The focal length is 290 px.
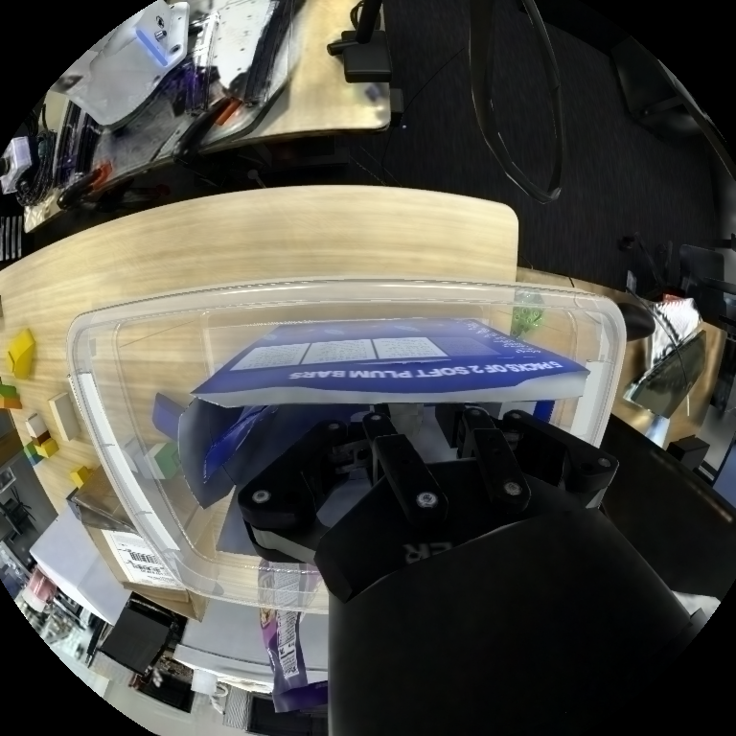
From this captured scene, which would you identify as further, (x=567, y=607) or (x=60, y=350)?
(x=60, y=350)

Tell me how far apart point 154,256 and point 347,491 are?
281 mm

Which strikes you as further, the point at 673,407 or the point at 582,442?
the point at 673,407

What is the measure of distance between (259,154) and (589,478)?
99.5cm

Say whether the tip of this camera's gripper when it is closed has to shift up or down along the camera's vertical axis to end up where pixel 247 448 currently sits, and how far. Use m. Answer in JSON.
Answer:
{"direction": "down", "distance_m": 0.033}

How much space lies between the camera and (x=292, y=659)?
0.147m

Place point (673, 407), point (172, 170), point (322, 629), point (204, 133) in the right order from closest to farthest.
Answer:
point (204, 133) < point (673, 407) < point (322, 629) < point (172, 170)

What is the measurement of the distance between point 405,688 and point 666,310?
28.89 inches

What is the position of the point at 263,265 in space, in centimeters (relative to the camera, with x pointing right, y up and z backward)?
(-9.2, 9.0, -23.6)

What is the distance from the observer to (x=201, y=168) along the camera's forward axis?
26.7cm

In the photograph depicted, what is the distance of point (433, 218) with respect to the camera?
0.747ft

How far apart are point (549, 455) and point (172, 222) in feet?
1.112

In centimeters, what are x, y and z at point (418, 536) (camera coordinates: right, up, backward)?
(1.3, -4.2, -6.4)

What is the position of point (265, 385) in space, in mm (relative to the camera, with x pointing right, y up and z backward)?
(-37, -6, -100)

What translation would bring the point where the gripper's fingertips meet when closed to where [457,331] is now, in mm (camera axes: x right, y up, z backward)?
(37, 45, -23)

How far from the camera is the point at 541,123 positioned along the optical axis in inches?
32.64

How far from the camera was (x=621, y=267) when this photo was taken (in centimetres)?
104.9

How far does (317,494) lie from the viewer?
0.101 m

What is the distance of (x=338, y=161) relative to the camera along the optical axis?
82.1 cm

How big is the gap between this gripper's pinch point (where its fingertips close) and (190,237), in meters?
0.245

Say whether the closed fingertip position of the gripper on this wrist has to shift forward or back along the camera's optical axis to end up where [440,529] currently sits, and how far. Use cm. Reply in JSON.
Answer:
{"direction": "back", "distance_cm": 10.5}

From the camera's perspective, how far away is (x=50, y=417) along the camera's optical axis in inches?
10.91

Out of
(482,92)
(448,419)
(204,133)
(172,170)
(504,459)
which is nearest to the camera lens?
(482,92)

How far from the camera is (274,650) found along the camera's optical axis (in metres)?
0.179

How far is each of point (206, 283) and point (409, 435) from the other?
22.3 centimetres

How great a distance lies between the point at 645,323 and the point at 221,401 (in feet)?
1.936

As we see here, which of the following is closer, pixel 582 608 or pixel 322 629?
pixel 582 608
